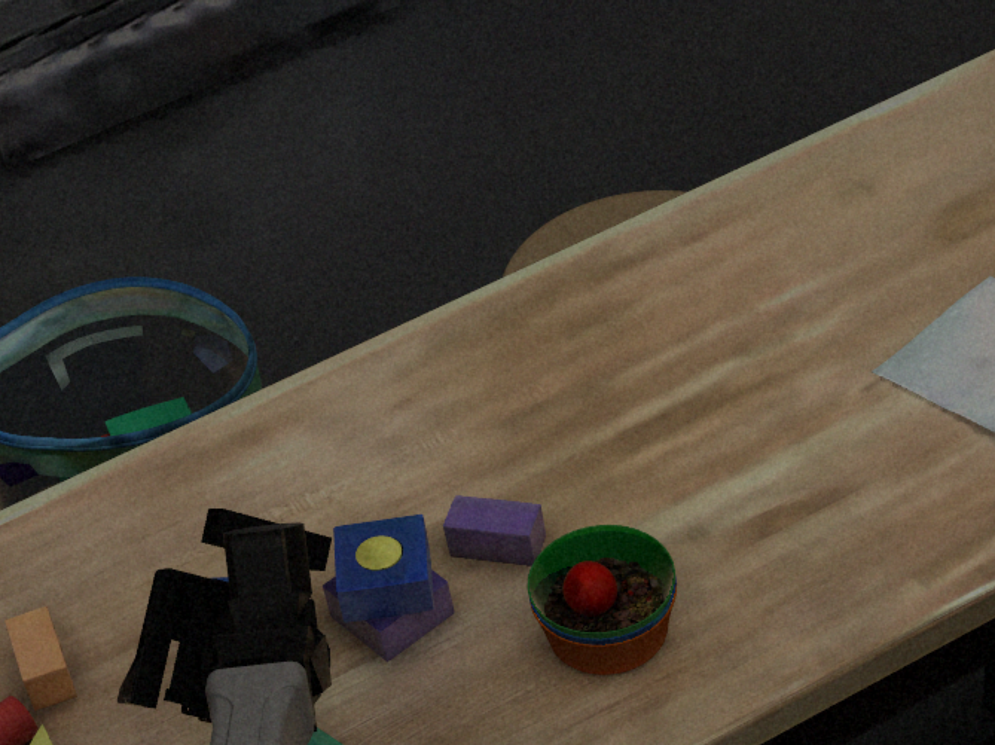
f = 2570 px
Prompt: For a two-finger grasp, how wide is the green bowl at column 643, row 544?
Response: 0.12 m or so.

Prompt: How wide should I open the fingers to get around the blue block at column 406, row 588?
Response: About 0.08 m across.

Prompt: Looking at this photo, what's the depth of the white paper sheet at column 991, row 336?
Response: It's roughly 2.31 m from the lens.

